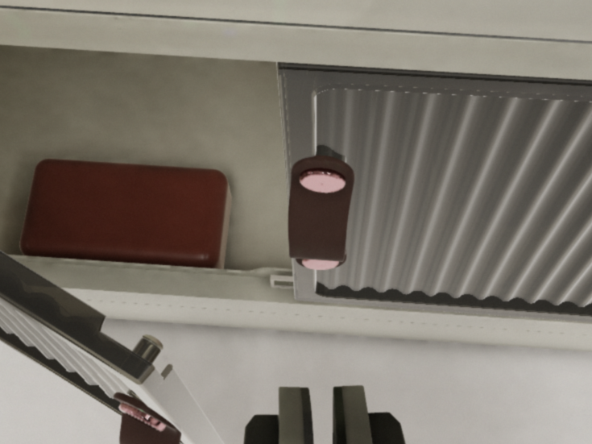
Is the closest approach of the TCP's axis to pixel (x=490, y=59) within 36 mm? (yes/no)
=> No.
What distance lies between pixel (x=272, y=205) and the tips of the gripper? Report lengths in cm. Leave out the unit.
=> 29.7
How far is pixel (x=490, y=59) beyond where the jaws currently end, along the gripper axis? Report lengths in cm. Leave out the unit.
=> 4.8
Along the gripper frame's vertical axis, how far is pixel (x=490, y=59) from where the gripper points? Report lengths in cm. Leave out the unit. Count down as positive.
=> -7.4
